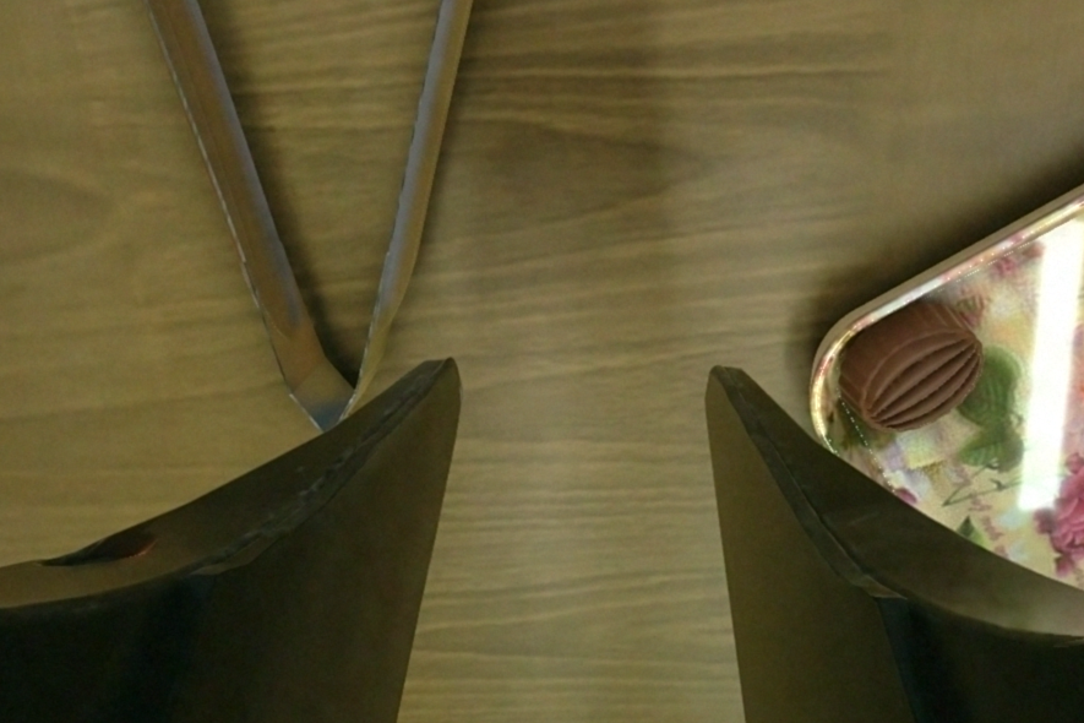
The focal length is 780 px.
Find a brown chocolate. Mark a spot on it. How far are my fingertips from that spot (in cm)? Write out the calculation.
Where the fingertips would meet: pixel (582, 360), depth ≈ 14.0 cm
Brown chocolate: pixel (935, 360), depth ≈ 19.2 cm
Forward = object depth − fingertip depth = 19.2 − 14.0 = 5.2 cm
Right of the fingertips ≈ 8.5 cm
Down from the fingertips ≈ 0.6 cm
Straight-line distance = √(forward² + right² + down²) = √(5.2² + 8.5² + 0.6²) = 10.0 cm
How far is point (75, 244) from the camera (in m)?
0.209
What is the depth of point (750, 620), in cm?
11.0
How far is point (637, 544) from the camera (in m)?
0.232
